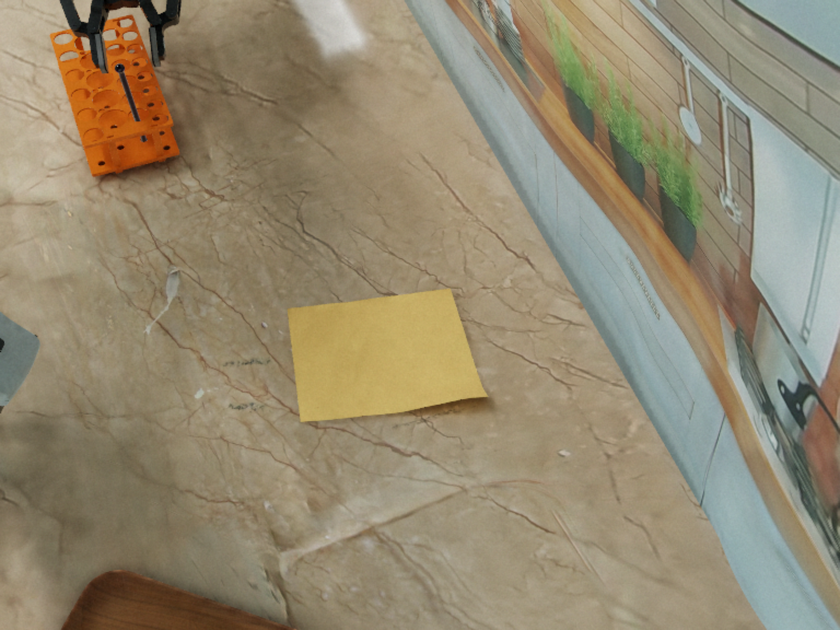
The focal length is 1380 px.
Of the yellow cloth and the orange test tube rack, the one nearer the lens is the yellow cloth.
